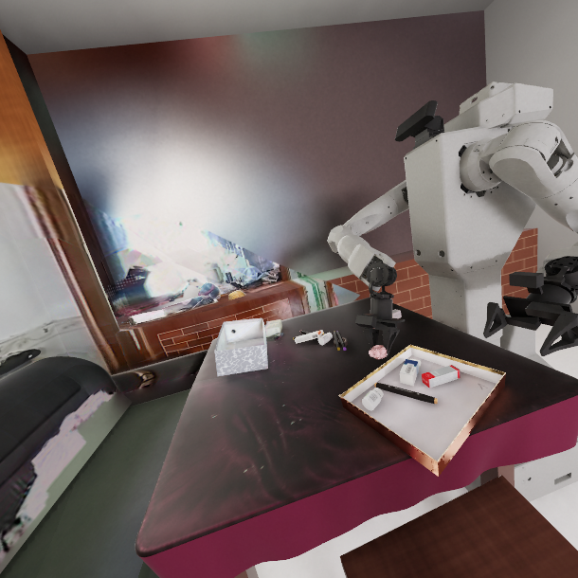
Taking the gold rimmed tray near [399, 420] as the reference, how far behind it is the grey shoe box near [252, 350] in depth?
About 31.2 cm.
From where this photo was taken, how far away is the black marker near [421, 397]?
About 55.8 cm.
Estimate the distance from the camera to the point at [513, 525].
About 52.8 cm.
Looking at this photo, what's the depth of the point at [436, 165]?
About 73.4 cm.
